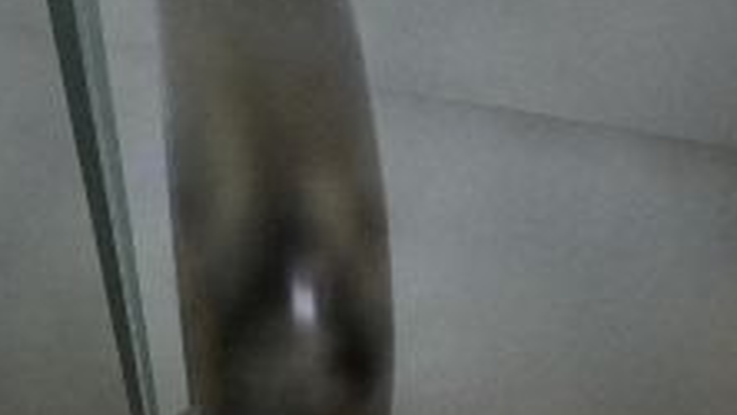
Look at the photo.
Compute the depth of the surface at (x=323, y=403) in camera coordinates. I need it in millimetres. Approximately 88 mm
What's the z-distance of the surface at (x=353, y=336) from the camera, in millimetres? Approximately 87 mm
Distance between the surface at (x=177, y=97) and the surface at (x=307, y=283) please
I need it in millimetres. Approximately 20 mm
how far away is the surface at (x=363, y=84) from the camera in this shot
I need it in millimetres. Approximately 89 mm
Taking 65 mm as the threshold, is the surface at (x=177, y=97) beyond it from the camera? Yes
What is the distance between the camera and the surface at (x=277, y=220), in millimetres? Approximately 83 mm
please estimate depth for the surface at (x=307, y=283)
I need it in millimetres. Approximately 84 mm
